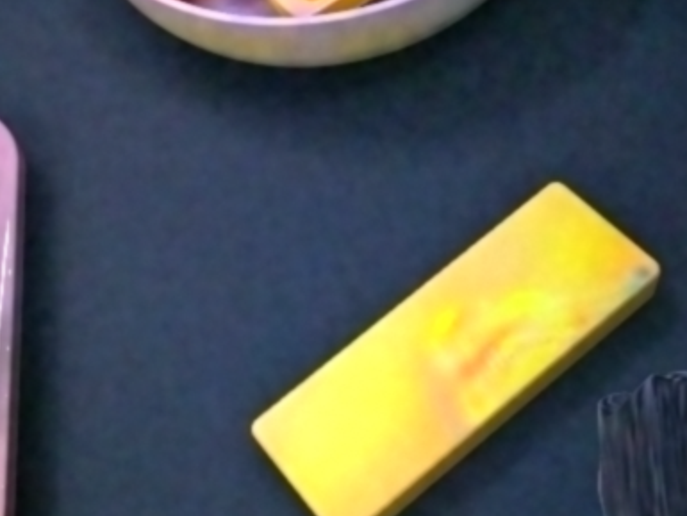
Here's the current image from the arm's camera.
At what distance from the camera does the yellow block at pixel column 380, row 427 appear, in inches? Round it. 8
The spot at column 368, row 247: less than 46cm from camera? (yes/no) Yes.
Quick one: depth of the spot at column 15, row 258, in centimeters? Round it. 22
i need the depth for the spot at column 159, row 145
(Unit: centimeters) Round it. 25
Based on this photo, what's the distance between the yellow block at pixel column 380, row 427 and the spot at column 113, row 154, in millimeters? 91
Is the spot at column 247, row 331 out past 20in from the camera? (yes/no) No.
